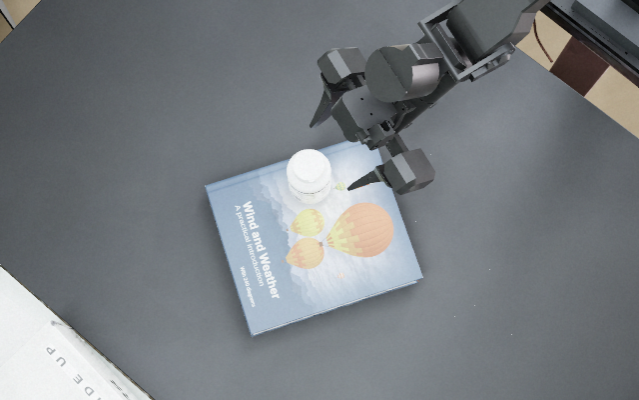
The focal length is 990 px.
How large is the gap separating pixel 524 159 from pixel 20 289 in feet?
2.349

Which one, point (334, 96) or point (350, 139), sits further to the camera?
point (334, 96)

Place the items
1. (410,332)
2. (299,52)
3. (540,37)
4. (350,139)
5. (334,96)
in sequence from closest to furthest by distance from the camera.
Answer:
(350,139)
(334,96)
(410,332)
(299,52)
(540,37)

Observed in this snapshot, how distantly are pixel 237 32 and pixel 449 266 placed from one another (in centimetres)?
44.6

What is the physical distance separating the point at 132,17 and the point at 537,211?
63.2 centimetres

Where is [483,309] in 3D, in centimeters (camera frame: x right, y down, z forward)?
(21.9, 14.6, 132.4)

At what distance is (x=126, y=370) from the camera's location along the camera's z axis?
1.310 metres

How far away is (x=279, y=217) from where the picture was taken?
130.8cm

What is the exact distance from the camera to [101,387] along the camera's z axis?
122.0cm

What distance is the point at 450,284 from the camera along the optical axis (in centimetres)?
133.1

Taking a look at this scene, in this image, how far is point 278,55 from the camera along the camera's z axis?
4.608ft

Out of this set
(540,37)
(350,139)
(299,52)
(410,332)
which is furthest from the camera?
(540,37)

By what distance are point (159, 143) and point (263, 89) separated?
0.163 meters

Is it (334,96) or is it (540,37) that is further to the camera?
(540,37)

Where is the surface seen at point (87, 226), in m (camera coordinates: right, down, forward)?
(-0.317, 0.036, 1.353)

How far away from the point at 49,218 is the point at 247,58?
352 mm

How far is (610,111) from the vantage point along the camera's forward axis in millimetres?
2148

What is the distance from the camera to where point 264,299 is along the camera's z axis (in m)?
1.285

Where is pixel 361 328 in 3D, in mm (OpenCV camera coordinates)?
(56, 171, 1320)

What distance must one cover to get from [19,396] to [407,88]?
617 millimetres

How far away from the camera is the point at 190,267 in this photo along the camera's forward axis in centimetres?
134.0

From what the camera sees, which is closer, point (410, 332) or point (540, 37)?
point (410, 332)

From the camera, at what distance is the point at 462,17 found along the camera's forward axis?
3.378ft
